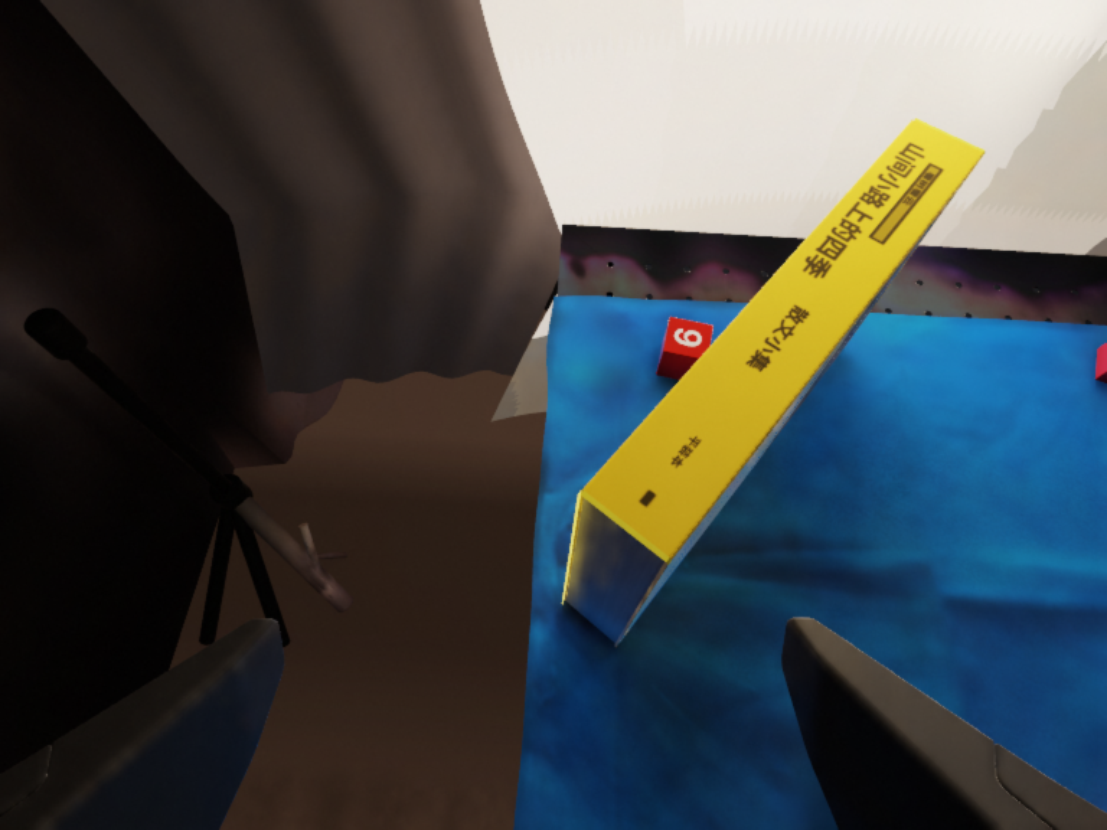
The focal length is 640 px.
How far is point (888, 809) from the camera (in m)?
0.08
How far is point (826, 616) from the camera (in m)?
0.37
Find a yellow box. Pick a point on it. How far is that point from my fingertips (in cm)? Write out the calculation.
Where the fingertips would meet: at (532, 643), depth ≈ 11.2 cm
Yellow box: at (682, 487), depth ≈ 22.5 cm
Forward = object depth - fingertip depth = 22.5 - 11.2 = 11.3 cm
Right of the fingertips ≈ 4.9 cm
Down from the fingertips ≈ -1.4 cm
Straight-line distance = sqrt(forward^2 + right^2 + down^2) = sqrt(11.3^2 + 4.9^2 + (-1.4)^2) = 12.4 cm
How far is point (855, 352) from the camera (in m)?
0.46
